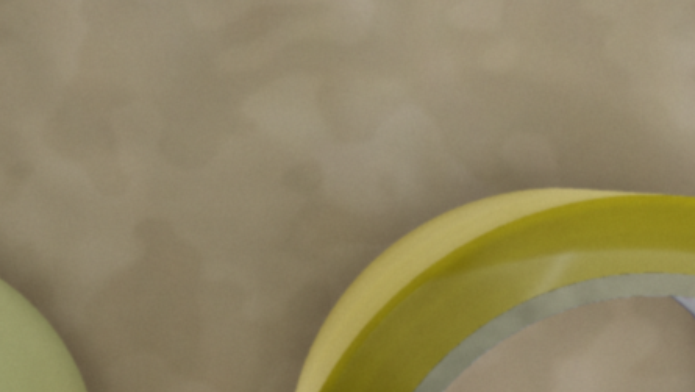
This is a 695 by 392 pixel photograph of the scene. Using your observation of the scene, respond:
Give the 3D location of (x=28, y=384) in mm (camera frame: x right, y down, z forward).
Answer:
(-52, 31, 130)

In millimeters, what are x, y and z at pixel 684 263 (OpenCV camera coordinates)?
(46, 9, 109)

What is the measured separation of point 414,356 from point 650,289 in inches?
1.30

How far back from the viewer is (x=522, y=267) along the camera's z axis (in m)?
0.108

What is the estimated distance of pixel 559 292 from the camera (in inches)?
4.26

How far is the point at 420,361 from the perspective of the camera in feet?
0.355

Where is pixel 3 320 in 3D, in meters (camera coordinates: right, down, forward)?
(-0.059, 0.021, 0.137)

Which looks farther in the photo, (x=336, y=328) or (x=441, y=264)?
(x=336, y=328)

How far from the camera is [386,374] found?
0.108 metres

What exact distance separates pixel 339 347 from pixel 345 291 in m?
0.037

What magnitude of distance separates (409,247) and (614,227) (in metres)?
0.037

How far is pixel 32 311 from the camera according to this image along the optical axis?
0.149 meters

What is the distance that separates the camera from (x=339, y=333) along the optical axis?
0.405ft

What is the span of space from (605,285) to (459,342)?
0.021 metres

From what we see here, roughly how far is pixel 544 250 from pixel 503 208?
0.019 metres

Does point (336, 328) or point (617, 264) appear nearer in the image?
point (617, 264)

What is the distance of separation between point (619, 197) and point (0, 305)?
10.5cm

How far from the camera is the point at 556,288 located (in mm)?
108

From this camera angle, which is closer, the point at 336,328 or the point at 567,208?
the point at 567,208

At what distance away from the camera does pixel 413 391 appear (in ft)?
0.355

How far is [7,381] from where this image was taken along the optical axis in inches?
4.89
